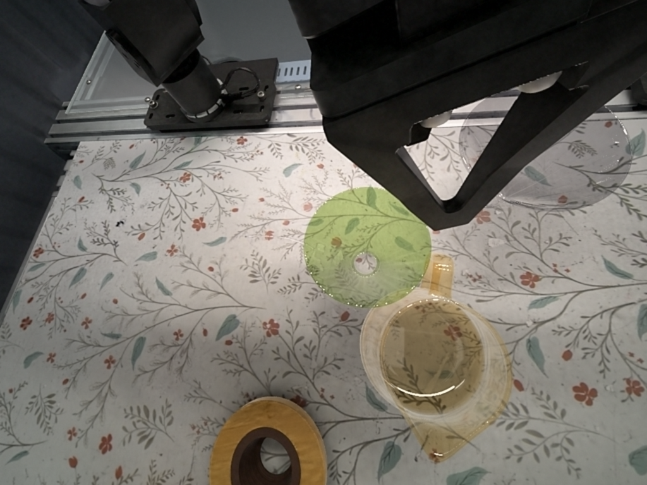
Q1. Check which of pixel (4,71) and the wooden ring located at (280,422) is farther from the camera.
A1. Pixel (4,71)

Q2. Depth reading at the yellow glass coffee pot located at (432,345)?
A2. 224 mm

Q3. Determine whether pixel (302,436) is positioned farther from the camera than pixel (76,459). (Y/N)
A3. N

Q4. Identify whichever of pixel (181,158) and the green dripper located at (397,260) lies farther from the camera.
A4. Pixel (181,158)

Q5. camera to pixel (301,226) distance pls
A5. 286 mm

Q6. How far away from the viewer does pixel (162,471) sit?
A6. 236 mm

